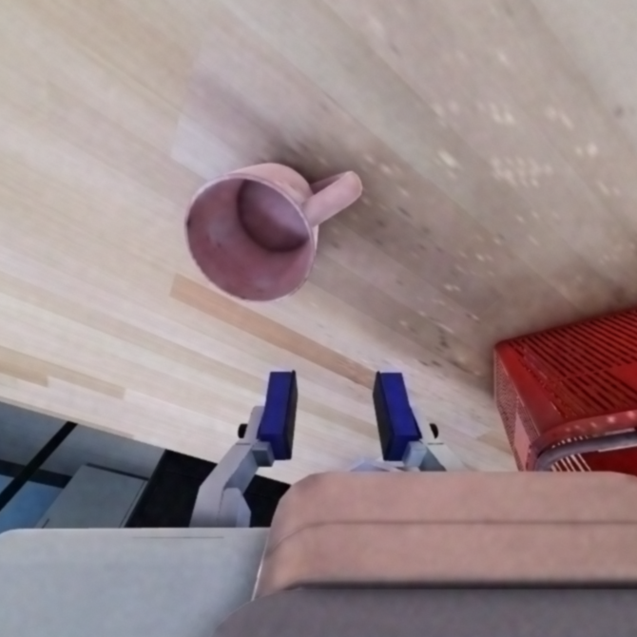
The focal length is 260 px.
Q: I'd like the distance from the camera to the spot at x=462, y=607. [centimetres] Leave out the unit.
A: 3.0
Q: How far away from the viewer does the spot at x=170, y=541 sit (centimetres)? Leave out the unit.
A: 6.4
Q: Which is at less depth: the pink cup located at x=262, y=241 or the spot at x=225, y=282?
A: spot at x=225, y=282
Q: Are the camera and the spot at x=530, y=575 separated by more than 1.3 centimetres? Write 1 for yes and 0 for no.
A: 1
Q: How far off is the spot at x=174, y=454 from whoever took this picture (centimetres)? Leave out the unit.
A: 68.8
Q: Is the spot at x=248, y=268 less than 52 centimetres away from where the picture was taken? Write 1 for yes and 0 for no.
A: 1
